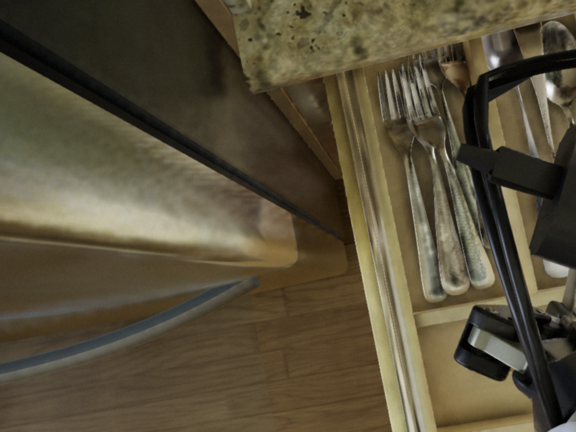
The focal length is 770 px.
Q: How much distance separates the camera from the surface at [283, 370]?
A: 1.464 m
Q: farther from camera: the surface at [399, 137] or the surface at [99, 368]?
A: the surface at [99, 368]
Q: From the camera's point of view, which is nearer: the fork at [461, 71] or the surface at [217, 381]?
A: the fork at [461, 71]
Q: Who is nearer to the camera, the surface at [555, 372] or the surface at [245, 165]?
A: the surface at [555, 372]
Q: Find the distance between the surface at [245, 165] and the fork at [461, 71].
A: 0.205 m
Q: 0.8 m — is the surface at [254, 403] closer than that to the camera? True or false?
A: false
